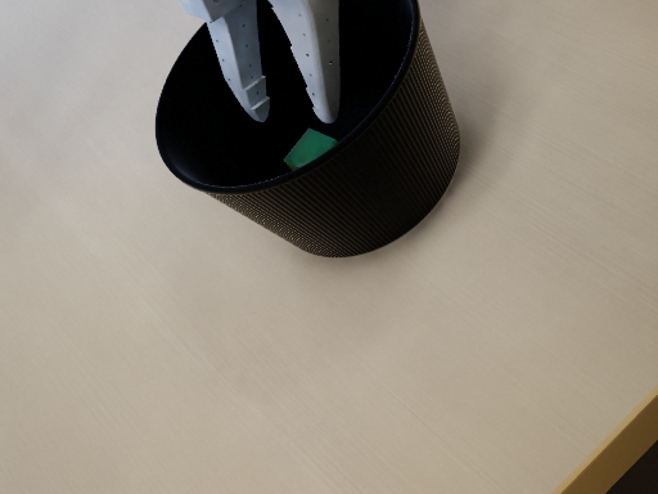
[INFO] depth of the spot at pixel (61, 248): 63.5cm
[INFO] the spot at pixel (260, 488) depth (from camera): 48.7cm
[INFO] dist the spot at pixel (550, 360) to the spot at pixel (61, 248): 29.8cm
